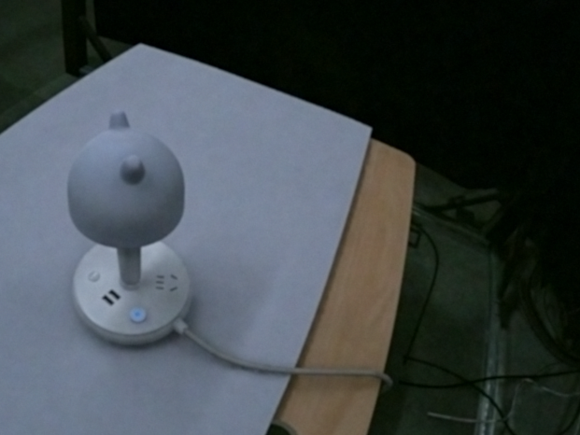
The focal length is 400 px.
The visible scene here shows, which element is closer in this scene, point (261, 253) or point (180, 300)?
point (180, 300)

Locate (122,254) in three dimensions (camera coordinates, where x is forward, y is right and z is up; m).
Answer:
(0.307, -0.137, -0.033)

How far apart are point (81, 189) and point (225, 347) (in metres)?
0.217

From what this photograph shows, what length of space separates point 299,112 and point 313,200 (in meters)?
0.213

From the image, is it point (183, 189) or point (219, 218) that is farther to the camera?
point (219, 218)

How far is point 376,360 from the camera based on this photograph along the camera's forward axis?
428 millimetres

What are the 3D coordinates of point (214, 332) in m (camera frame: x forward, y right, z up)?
(0.378, -0.072, -0.116)

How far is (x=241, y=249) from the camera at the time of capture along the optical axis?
454 millimetres

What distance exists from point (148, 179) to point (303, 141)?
16.39 inches

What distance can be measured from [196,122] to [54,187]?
0.799ft

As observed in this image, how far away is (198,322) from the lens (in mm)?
380

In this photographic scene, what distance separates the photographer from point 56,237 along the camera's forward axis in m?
0.389

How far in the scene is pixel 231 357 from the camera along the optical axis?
1.158 ft

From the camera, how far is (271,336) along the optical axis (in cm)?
39.2

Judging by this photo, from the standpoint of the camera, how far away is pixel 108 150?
0.743 feet

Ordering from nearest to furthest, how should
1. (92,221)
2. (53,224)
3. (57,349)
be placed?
(92,221) < (57,349) < (53,224)

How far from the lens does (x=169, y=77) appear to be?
656 millimetres
